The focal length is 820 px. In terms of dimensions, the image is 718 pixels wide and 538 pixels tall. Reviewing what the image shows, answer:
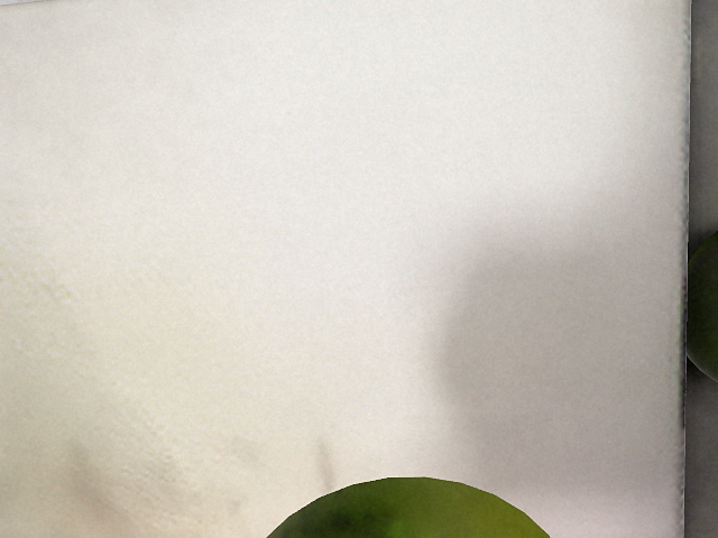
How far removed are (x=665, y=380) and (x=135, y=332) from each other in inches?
4.82

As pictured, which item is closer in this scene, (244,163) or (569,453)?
(244,163)

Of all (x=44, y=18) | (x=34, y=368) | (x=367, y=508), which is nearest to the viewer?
(x=367, y=508)

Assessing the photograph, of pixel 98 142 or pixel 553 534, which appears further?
pixel 553 534

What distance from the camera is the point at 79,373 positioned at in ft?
0.622

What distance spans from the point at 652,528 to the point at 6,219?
6.60 inches

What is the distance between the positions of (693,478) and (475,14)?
12.9 centimetres

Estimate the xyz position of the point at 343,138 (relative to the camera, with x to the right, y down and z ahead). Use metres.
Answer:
(-0.003, -0.028, 0.175)

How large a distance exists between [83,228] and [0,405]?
48 mm

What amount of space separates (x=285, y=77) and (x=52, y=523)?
0.122m

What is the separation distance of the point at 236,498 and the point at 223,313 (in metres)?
0.047

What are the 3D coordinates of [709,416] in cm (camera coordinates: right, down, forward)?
(8.7, 3.7, 20.6)

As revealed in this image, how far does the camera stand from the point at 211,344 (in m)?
0.188

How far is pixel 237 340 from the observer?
0.615 ft

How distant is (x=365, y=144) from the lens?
0.175 meters

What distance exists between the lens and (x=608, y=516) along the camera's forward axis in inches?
7.91

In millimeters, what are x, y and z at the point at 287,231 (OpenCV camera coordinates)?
(-16, -8, 180)

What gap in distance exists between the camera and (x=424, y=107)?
0.173 m

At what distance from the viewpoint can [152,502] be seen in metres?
0.199

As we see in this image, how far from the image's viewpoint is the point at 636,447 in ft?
0.642

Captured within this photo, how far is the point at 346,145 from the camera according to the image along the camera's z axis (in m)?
0.175

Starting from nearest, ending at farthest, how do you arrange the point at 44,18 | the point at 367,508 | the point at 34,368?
1. the point at 367,508
2. the point at 44,18
3. the point at 34,368
